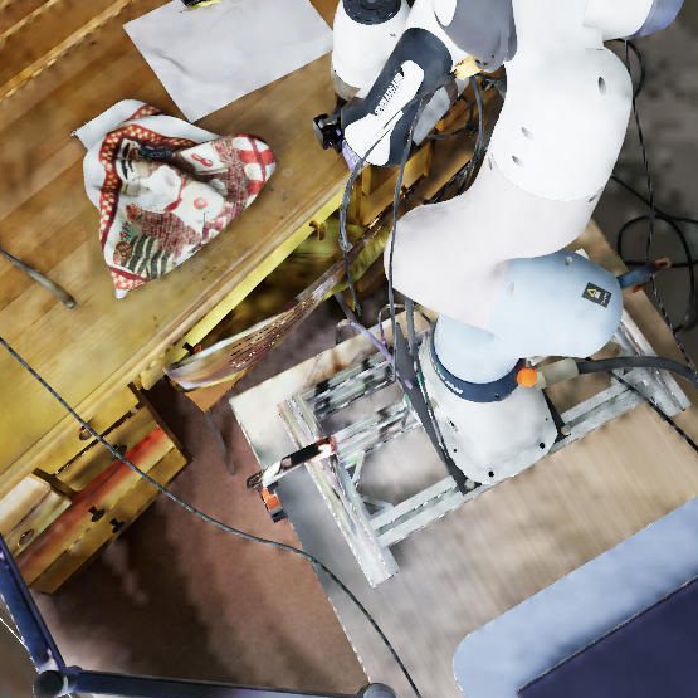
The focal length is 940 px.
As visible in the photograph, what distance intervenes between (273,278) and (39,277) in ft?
1.455

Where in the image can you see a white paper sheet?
(233, 60)

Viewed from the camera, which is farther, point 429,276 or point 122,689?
point 122,689

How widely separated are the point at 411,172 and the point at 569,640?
3.194ft

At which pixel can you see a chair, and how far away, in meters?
(234, 359), 1.430 meters

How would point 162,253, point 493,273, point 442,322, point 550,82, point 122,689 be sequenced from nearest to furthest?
point 550,82 → point 493,273 → point 122,689 → point 442,322 → point 162,253

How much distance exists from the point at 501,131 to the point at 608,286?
231 millimetres

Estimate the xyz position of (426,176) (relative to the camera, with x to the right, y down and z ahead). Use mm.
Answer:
(154, -340, 1823)

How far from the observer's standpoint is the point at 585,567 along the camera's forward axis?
1.041m

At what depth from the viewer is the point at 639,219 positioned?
88.32 inches

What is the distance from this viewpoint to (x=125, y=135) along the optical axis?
1.397 metres

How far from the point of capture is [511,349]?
999 mm

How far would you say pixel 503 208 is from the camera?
2.688ft

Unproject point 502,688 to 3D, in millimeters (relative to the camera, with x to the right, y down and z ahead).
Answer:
(162, 353, 1003)

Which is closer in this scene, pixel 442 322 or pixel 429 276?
pixel 429 276

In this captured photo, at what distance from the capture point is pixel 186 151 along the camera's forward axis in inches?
54.62

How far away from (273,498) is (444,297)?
504mm

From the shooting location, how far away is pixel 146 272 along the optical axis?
134.4 cm

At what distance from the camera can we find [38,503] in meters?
1.477
